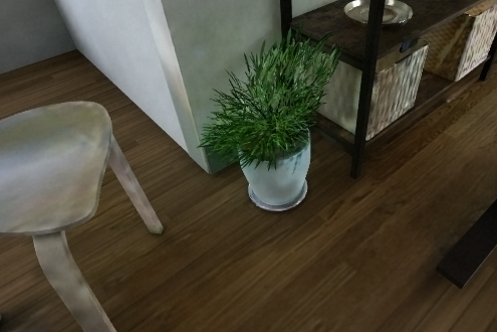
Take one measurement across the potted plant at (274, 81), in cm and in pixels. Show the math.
Physical span ≈ 41.7 cm
Opposite edges: (246, 178), (290, 27)
Span in the image = √((290 − 246)² + (178 − 27)²) = 157 px
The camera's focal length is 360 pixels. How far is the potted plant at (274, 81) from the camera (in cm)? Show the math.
Distance = focal length × physical span / span in the image = 360 × 41.7 / 157 = 95.6 cm
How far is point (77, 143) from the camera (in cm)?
61.5
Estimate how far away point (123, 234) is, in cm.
105.0
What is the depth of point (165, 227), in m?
1.065
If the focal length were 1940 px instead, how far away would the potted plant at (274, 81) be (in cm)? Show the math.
Distance = focal length × physical span / span in the image = 1940 × 41.7 / 157 = 515.3 cm
